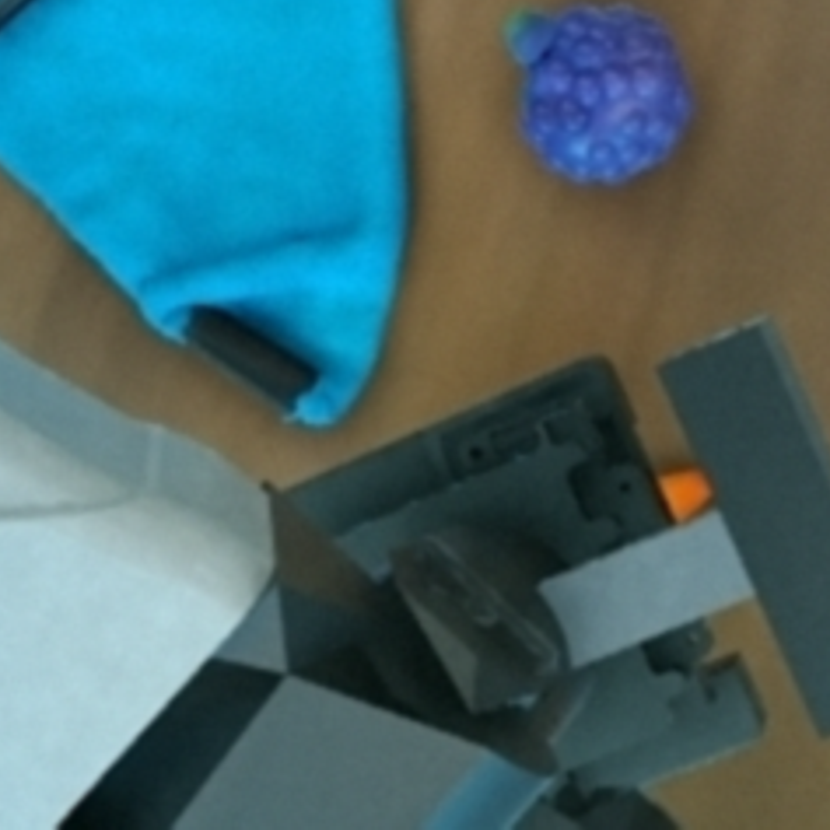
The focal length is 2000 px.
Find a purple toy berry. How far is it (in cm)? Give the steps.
Position in the image: (590, 64)
Edge pixels: (589, 7), (619, 182)
Apparent span = sqrt((619 - 589)^2 + (182 - 7)^2) = 178 px
Physical span ≈ 5.6 cm
Depth = focal length * physical span / apparent span = 2000 * 5.6 / 178 = 62.9 cm
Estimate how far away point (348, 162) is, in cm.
65.3
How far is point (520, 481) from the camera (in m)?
0.482
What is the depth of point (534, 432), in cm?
49.9
